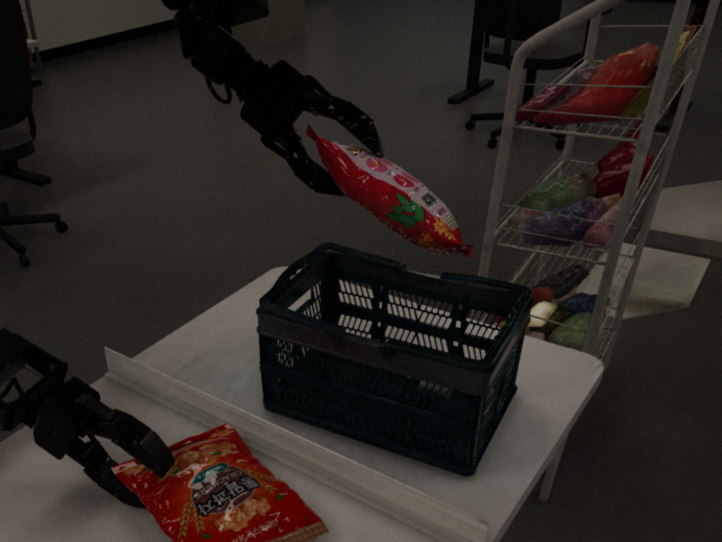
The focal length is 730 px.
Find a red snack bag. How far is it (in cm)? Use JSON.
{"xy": [413, 215], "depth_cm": 78.4}
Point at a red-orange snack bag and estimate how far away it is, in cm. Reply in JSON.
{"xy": [213, 512], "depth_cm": 79.3}
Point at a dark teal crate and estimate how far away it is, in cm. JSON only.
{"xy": [464, 409], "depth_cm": 84.5}
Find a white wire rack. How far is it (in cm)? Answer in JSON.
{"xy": [534, 41], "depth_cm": 137.1}
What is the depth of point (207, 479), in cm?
83.0
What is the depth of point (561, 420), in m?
0.969
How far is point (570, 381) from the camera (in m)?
1.042
